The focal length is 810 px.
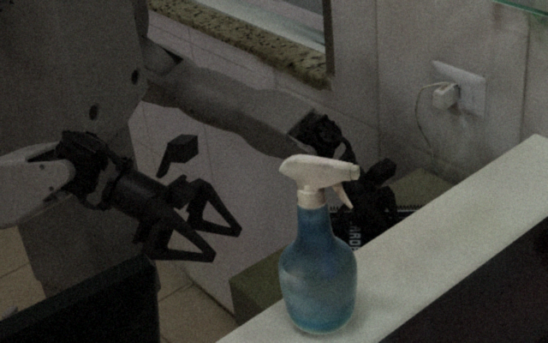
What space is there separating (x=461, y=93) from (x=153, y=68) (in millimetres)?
604

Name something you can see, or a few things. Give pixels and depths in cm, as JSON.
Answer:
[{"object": "blue spray bottle", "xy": [332, 271], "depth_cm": 95.5}, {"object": "white charger", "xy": [444, 96], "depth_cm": 141.6}]

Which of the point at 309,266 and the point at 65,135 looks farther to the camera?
the point at 65,135

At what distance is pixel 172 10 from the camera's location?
212.3 centimetres

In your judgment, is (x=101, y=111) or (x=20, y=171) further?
(x=101, y=111)

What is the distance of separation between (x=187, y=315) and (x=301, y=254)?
70.72 inches

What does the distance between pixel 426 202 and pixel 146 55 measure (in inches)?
24.56

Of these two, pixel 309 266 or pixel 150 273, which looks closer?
pixel 150 273

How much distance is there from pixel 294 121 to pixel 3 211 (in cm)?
57.4

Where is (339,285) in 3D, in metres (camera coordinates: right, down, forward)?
(0.077, 0.135, 0.959)

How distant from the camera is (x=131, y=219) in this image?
150.4cm

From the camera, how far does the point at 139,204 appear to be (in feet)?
3.302

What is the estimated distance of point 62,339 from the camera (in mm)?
585

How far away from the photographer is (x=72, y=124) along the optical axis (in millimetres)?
1237

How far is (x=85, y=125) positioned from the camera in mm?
1235

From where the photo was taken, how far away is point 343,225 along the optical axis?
1.468m

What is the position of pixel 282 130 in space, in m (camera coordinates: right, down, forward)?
(0.016, -0.072, 1.440)

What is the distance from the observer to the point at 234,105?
59.40 inches
